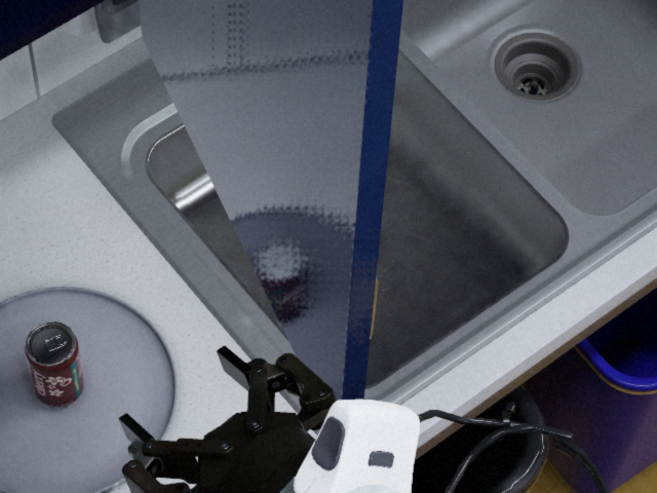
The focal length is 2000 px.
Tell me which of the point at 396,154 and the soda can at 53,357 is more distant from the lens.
The point at 396,154.

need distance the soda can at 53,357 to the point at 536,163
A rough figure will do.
~0.7 m.

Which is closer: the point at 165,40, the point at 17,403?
The point at 165,40.

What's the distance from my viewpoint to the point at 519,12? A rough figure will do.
~2.7 m.

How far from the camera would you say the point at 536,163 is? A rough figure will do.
~2.6 m.

